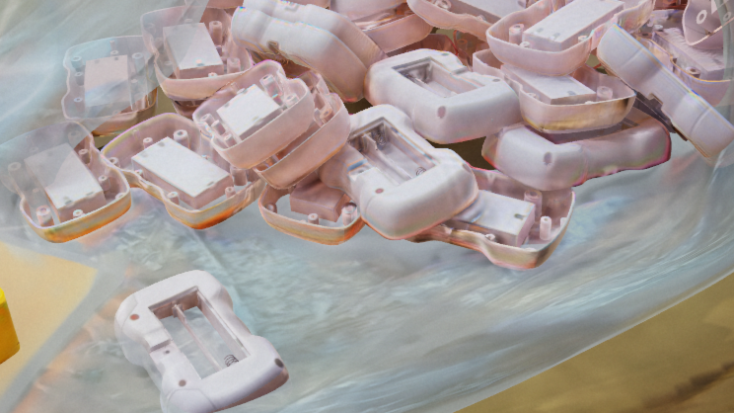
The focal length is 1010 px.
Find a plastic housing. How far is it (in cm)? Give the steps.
Location: (651, 87)
Opposite edges: (600, 37), (725, 147)
Size in the image = sqrt((725 - 600)^2 + (147 - 37)^2) = 167 px
Actual size ≈ 8.1 cm
Depth = focal length * actual size / size in the image = 1010 * 8.1 / 167 = 49.0 cm
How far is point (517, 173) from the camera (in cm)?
49.3
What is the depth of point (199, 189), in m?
0.521
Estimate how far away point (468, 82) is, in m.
0.524
